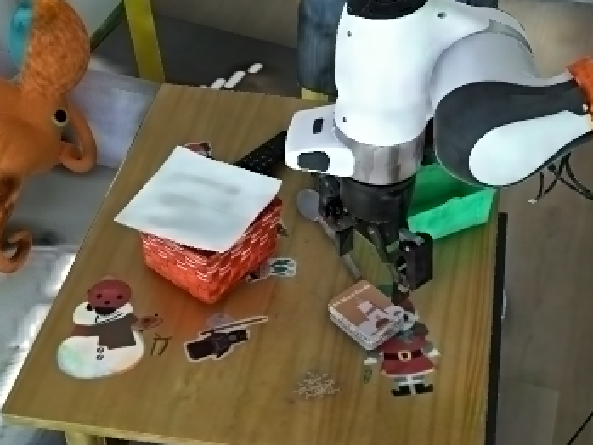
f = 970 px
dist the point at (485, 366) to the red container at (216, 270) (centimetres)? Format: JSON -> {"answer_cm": 31.9}
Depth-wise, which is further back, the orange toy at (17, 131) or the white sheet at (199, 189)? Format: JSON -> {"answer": "orange toy"}
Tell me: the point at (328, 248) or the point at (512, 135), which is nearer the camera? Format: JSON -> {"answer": "point at (512, 135)"}
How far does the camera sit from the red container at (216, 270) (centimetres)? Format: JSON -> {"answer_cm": 109.4}
